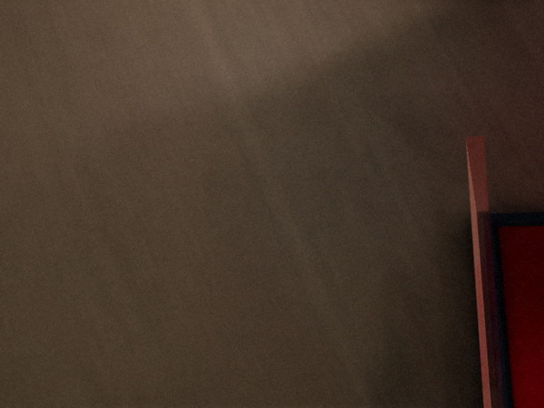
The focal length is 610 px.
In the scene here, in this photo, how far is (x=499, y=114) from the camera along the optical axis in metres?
0.23

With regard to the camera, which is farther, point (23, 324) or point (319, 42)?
point (319, 42)

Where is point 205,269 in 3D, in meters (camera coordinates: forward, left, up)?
(0.218, 0.024, -0.023)

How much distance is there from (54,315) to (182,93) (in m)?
0.09

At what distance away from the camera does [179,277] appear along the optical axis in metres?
0.22

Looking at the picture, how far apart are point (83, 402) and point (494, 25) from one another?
0.673 ft

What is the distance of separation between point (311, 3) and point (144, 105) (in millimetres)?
77

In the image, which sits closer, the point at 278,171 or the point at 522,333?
the point at 522,333

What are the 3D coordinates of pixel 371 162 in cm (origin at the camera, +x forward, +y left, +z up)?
(22.5, -3.7, 1.5)

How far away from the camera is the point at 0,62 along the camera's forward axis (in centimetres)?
23.8

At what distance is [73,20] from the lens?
0.24 meters

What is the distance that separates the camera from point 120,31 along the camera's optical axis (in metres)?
0.24

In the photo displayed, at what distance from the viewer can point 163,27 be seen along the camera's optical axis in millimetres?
240

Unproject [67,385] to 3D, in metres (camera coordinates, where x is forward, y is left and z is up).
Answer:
(0.210, 0.070, -0.063)

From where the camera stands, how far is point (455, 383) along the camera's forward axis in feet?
0.68

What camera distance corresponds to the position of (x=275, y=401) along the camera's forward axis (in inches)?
8.15

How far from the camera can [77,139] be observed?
230mm

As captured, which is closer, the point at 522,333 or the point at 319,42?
the point at 522,333

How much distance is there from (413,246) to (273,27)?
0.10 metres

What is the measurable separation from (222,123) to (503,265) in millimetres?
112
